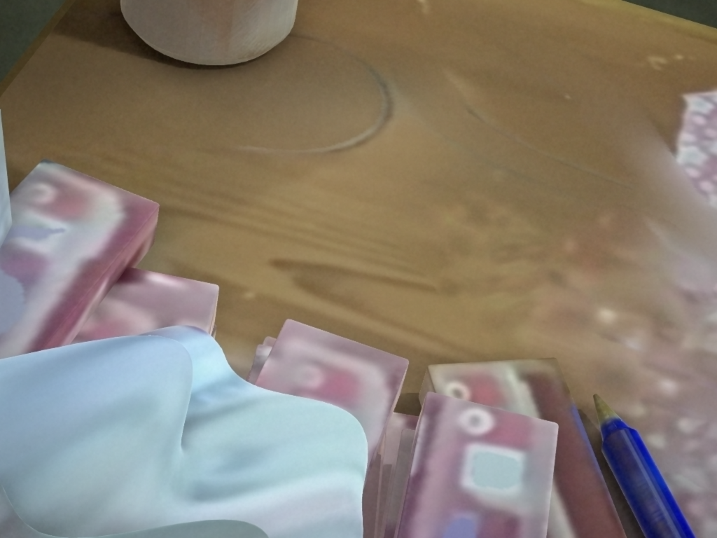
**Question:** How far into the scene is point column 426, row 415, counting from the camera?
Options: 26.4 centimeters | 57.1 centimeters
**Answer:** 26.4 centimeters

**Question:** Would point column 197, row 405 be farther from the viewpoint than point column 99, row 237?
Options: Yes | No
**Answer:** No

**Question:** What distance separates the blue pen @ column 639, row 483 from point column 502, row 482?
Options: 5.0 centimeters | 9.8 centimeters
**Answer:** 5.0 centimeters

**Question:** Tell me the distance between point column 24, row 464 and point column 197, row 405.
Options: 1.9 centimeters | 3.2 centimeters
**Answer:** 3.2 centimeters

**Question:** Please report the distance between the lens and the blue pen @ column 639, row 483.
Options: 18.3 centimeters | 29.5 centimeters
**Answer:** 29.5 centimeters

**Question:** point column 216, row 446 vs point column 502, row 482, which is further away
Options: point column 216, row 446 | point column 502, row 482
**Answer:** point column 502, row 482

